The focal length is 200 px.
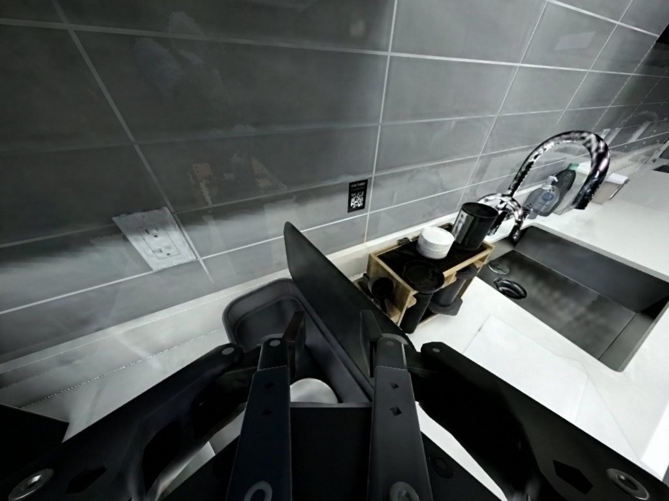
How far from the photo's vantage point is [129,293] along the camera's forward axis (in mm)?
367

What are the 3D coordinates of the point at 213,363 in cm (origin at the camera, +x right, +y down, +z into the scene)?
(-4.7, 4.4, 7.8)

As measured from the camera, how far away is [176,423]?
64 millimetres

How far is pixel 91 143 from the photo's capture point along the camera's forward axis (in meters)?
0.246

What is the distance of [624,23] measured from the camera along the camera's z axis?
1.932 ft

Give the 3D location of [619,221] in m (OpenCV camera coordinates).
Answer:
(1.297, -0.132, 0.911)

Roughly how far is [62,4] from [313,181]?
0.322 metres

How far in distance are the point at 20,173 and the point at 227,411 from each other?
0.390 meters

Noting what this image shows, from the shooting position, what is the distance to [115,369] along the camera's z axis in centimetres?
42.1

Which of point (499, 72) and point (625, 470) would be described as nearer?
point (625, 470)

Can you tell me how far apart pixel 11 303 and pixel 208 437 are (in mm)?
487

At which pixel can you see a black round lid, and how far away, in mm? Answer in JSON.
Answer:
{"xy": [430, 281], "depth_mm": 358}

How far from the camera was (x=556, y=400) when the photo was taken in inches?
15.19

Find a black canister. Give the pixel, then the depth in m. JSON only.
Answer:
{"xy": [471, 214], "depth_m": 0.388}

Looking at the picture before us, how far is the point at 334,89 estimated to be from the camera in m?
0.335

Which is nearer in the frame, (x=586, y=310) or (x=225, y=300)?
(x=225, y=300)

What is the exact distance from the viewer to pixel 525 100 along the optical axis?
1.888 ft

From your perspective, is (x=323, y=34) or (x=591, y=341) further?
(x=591, y=341)

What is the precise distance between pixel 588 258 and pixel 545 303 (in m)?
0.269
